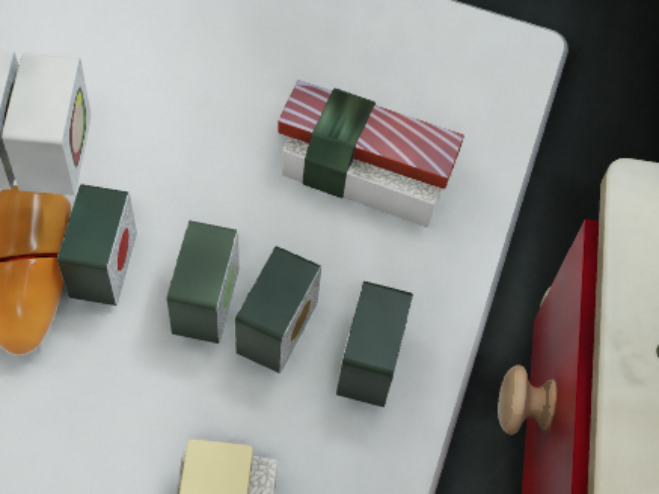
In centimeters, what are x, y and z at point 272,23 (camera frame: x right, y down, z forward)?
(-2.8, -11.0, 56.1)

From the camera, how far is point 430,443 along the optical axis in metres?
0.47

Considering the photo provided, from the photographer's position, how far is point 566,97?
1.838ft

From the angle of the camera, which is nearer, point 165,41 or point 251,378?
point 251,378

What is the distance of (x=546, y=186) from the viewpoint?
53.5 centimetres

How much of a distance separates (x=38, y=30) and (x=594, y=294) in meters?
0.30

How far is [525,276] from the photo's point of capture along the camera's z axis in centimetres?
51.2

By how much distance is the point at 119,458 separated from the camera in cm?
45.4

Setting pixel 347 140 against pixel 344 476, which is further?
pixel 347 140

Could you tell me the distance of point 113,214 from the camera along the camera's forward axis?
464mm

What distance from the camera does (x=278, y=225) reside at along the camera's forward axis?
20.00 inches

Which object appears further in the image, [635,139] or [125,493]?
[635,139]

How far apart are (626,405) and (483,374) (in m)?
0.13

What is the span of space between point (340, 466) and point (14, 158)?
0.17 m

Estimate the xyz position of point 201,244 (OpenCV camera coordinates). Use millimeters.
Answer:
(-51, -1, 460)

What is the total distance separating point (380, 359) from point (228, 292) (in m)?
0.07

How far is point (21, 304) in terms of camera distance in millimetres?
453
